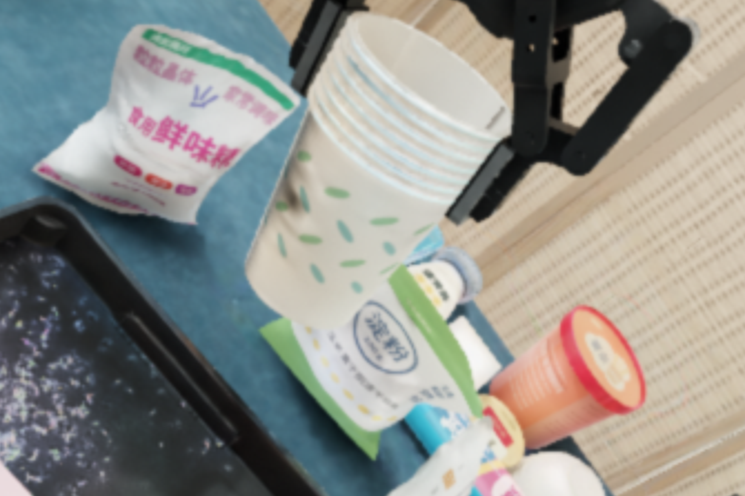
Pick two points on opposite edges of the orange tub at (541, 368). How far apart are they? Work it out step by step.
Actual size ~ 8.9 cm
Edge pixels: (522, 356), (570, 433)
Size in pixels = sqrt((570 - 522)**2 + (433 - 356)**2) = 91 px
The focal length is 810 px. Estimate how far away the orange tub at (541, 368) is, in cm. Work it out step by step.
Distance from the camera = focal length * actual size / size in pixels = 810 * 8.9 / 91 = 79.2 cm
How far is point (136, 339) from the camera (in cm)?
52.7
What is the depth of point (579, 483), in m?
0.74
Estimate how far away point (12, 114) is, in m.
0.56
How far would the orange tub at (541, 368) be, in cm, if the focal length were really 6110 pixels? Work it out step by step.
Distance from the camera = focal length * actual size / size in pixels = 6110 * 8.9 / 91 = 597.6 cm
